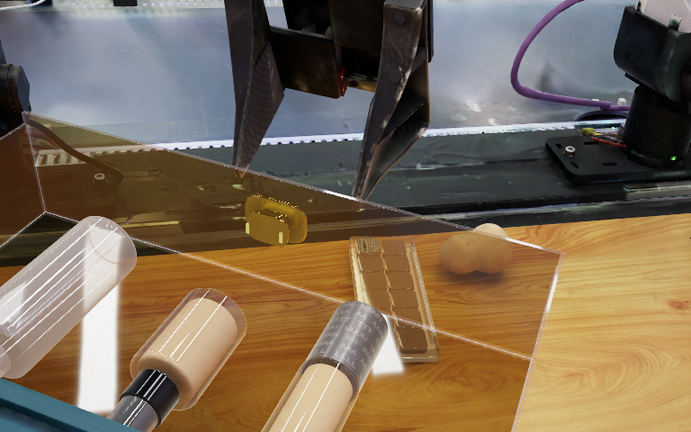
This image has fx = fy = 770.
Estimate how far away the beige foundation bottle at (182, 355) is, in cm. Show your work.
Physical size ≈ 3.6 cm
Opposite edges: (153, 333), (213, 378)
Apparent size = √((213 - 153)² + (378 - 333)²) = 75 px
Depth = focal length × physical size / apparent size = 770 × 3.6 / 75 = 37.0 cm
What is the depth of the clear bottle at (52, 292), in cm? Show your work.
Physical size ≈ 3.9 cm
Opposite edges: (26, 265), (80, 320)
Apparent size = √((80 - 26)² + (320 - 265)²) = 77 px
Depth = focal length × physical size / apparent size = 770 × 3.9 / 77 = 39.0 cm
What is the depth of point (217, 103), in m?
0.821
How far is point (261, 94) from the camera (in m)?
0.478
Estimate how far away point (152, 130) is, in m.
0.769
